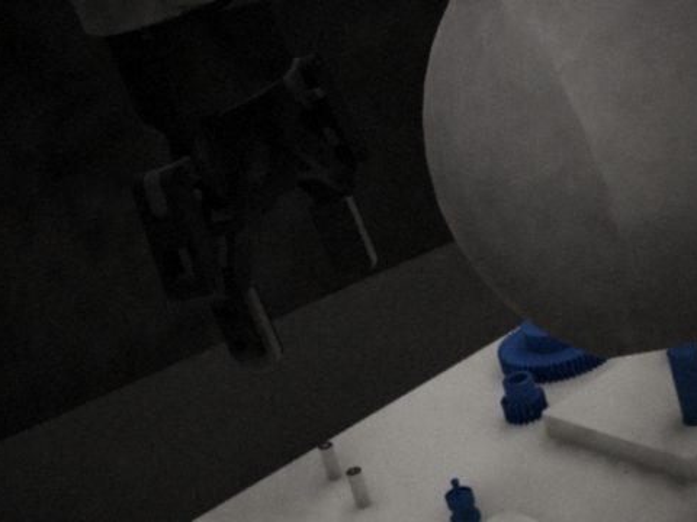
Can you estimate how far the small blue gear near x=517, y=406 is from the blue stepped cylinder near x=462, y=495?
9.0 cm.
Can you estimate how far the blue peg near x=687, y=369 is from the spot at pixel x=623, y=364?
9.3 cm.
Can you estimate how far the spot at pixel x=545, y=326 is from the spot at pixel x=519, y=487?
59.2 cm.
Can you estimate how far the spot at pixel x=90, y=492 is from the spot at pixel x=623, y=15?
80.8 cm.
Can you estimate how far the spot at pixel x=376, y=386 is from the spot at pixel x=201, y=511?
13.2 cm.
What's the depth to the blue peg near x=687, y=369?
110.8 cm.
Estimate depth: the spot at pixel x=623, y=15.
51.9 cm.
